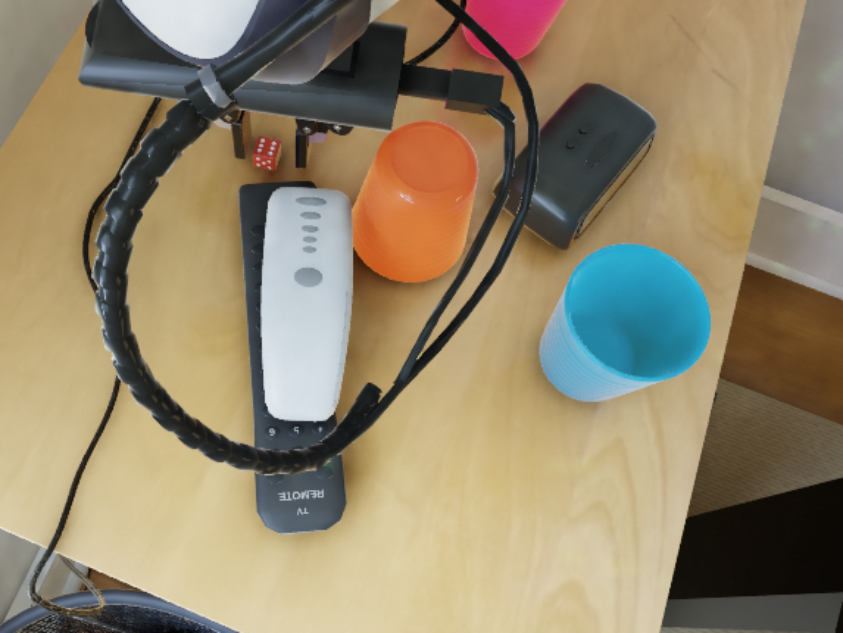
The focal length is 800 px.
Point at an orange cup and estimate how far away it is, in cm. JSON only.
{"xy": [434, 164], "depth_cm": 44.3}
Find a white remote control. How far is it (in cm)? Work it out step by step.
Position in the image: (292, 277)
Opposite edges: (307, 188), (307, 420)
Size in pixels = 420 − 188 = 232 px
Real size ≈ 13.4 cm
Distance from the camera = focal length × real size ÷ size in pixels = 800 × 13.4 ÷ 232 = 46.2 cm
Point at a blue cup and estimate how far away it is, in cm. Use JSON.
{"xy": [593, 334], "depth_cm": 49.9}
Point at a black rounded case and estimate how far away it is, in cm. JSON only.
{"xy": [590, 167], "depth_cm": 49.5}
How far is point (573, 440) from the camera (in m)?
0.479
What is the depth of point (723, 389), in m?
1.302
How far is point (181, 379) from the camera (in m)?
0.481
